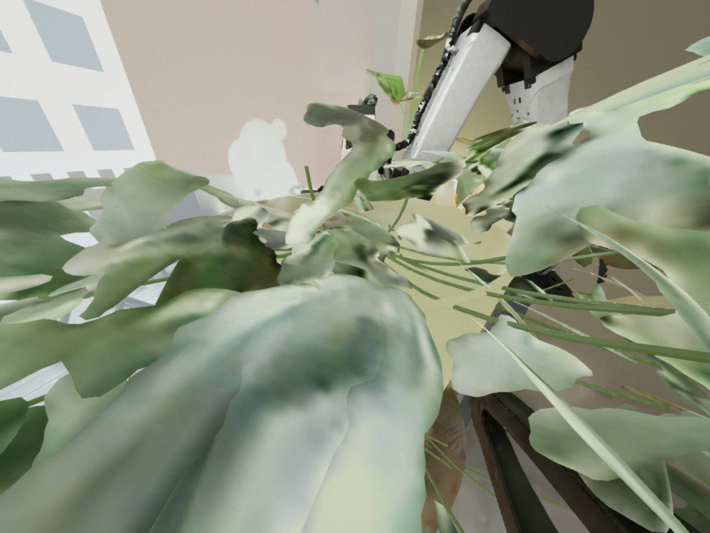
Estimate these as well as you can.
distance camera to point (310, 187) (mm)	82
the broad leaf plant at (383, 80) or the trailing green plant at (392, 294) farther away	broad leaf plant
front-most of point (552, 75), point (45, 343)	point (45, 343)
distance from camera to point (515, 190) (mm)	72
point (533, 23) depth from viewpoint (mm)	250
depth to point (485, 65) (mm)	279
